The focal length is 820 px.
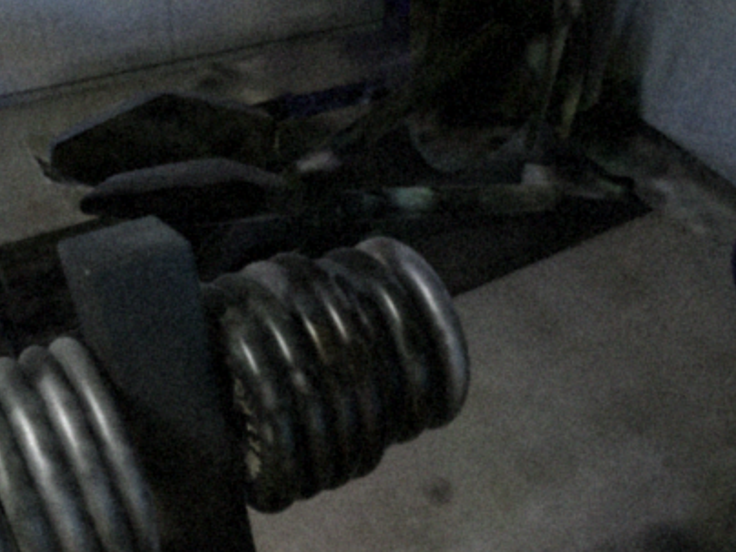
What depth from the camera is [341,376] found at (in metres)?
0.40

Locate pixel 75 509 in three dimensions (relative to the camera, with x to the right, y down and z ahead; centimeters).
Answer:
(-12.8, 10.2, 34.6)

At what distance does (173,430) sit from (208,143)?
140.1 centimetres

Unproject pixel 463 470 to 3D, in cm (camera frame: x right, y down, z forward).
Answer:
(19.7, 40.2, 166.1)

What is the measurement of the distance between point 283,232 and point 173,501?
4.366ft

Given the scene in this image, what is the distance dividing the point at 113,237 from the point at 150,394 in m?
0.08

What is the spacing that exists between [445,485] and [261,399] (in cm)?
131.0

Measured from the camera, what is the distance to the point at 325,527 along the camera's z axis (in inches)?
60.06

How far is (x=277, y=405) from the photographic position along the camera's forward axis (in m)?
0.39

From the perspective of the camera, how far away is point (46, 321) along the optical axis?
1809mm

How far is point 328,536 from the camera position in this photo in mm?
1512

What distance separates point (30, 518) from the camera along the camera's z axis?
1.106 ft

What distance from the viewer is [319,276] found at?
1.407 feet

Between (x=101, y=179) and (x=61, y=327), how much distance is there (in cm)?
37.2

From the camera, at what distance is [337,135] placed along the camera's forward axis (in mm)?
1575

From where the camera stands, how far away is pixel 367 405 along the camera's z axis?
413 millimetres

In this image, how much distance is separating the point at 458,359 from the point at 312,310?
90mm

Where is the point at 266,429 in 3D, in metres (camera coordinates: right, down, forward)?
(-0.049, 0.074, 0.390)
